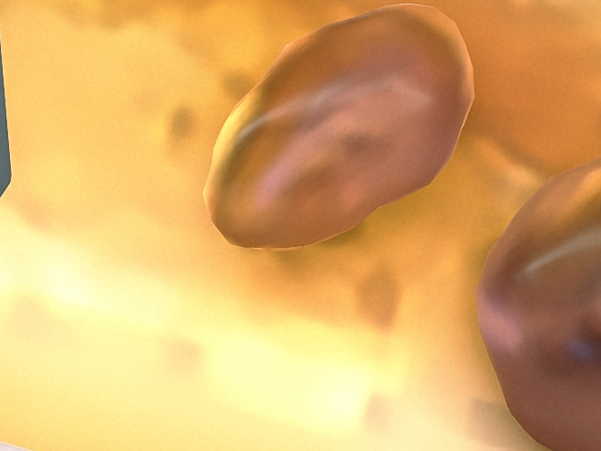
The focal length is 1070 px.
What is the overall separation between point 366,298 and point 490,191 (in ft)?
0.112

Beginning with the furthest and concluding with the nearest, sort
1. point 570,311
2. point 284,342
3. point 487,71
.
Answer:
point 487,71 → point 284,342 → point 570,311

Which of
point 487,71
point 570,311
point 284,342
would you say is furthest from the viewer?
point 487,71

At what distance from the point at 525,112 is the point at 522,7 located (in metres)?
0.027

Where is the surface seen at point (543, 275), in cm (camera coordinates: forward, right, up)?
(17.7, 4.0, -0.8)

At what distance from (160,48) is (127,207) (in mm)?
37

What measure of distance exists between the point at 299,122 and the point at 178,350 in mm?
48

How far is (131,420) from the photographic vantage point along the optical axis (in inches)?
7.43

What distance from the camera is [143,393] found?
0.191m

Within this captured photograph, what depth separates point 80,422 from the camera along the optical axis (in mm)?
188

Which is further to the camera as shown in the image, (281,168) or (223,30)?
(223,30)

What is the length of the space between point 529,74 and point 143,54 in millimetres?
81

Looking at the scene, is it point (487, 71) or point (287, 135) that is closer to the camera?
point (287, 135)

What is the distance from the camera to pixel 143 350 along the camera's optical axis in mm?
194

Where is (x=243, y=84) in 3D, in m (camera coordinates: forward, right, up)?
(0.220, -0.012, 0.029)

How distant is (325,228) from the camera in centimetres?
18.7

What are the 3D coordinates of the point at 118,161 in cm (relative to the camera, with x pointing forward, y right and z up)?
(21.1, -3.6, 1.3)

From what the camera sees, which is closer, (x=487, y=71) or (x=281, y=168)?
(x=281, y=168)

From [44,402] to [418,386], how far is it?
0.220 ft

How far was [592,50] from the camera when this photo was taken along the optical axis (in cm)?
22.6

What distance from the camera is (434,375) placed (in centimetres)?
19.4

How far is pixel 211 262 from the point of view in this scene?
0.202 m

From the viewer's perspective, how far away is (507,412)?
0.626ft
